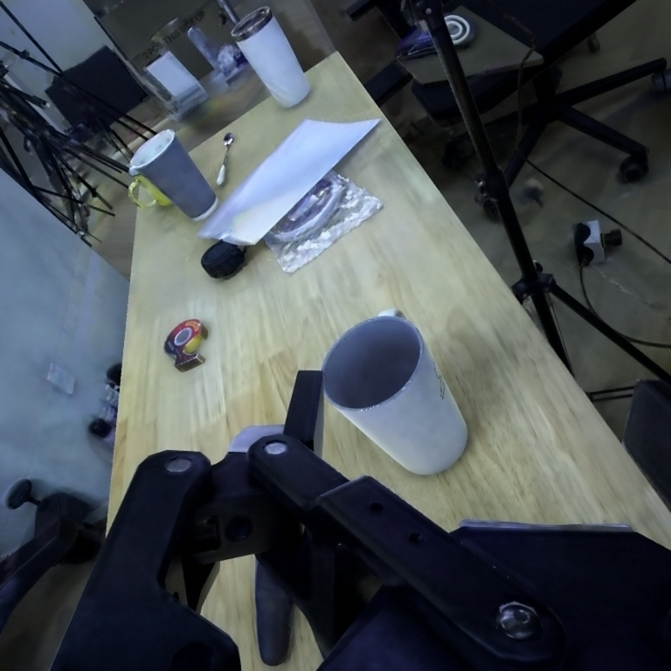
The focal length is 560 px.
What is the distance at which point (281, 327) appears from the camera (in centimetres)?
69.6

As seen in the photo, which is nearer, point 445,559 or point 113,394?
point 445,559

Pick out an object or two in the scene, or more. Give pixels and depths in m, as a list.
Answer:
- mug [360, 369]: 0.462 m
- grey cup [171, 161]: 0.895 m

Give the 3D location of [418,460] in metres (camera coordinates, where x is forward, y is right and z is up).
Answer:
(0.452, 0.067, -0.101)

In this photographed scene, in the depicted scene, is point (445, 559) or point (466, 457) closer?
point (445, 559)

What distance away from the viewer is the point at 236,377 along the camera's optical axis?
26.78 inches

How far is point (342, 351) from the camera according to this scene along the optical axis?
1.464ft

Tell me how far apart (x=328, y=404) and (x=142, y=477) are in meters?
0.481

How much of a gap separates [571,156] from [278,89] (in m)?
0.976

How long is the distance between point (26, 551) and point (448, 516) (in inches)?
52.24

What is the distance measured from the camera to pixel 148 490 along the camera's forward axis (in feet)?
0.329

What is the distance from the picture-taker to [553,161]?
1.647m

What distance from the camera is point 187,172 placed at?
3.024ft

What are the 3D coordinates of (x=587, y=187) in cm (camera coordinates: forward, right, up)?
(152.0, 68.5, 40.2)

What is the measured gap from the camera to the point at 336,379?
1.447 ft

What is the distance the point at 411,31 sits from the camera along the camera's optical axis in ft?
4.914

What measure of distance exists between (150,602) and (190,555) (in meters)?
0.032

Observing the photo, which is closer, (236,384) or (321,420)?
(321,420)
